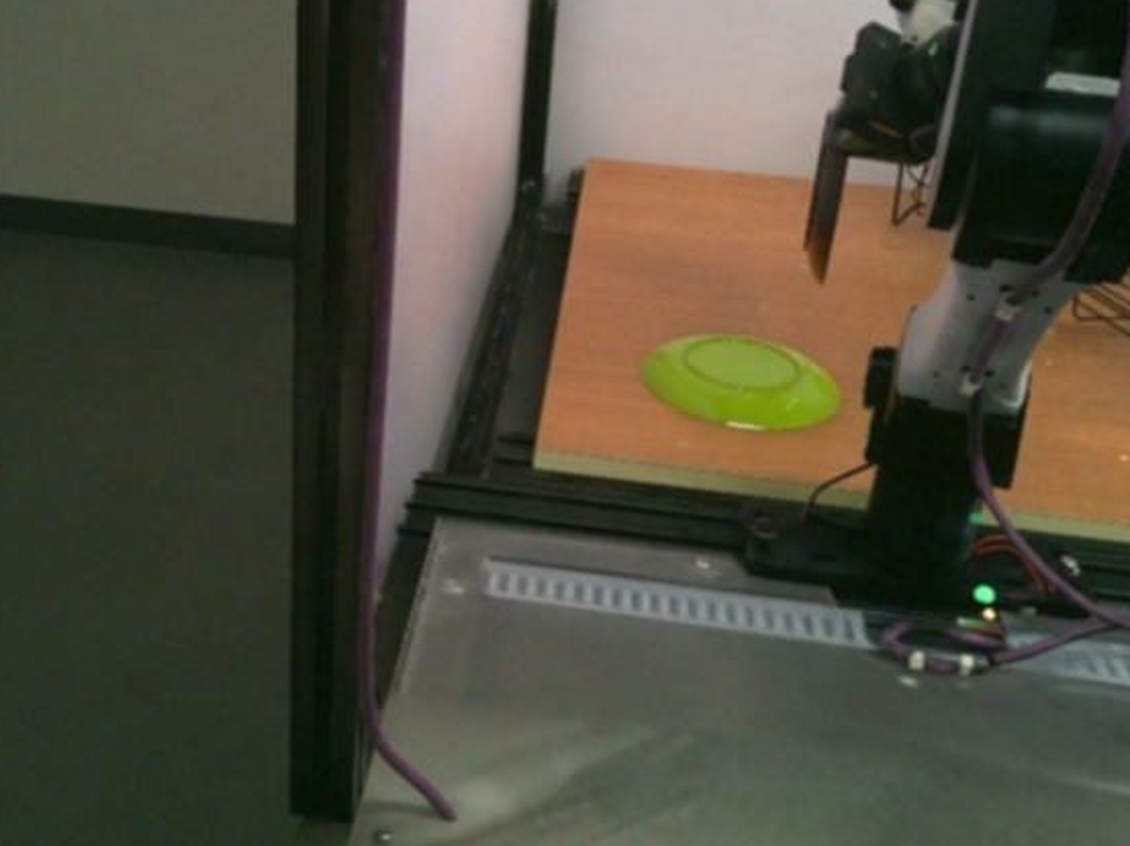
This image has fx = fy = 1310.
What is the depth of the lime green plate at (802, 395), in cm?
97.1
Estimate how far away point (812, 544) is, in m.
0.80
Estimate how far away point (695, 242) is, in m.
1.29
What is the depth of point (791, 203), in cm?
141.8
